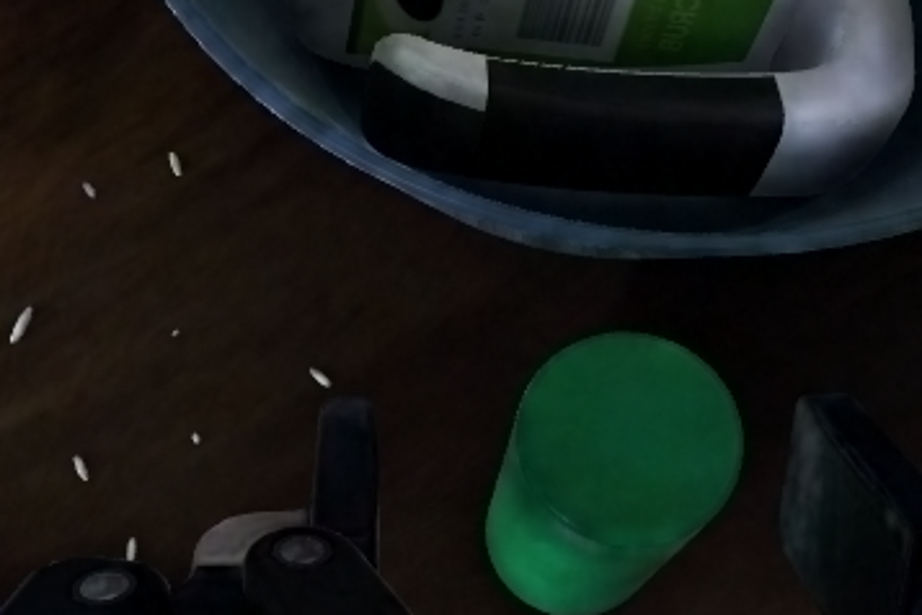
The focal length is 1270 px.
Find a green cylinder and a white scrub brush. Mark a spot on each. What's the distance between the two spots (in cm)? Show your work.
Green cylinder: at (597, 487), depth ≈ 16.1 cm
White scrub brush: at (776, 24), depth ≈ 21.9 cm
Gap in the image plane ≈ 9.0 cm
Depth gap = 21.9 − 16.1 = 5.8 cm
Total distance = √(gap in the image plane² + depth gap²) = √(9.0² + 5.8²) = 10.7 cm
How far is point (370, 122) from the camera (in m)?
0.199
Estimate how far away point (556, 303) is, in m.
0.230
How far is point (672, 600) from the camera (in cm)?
21.5
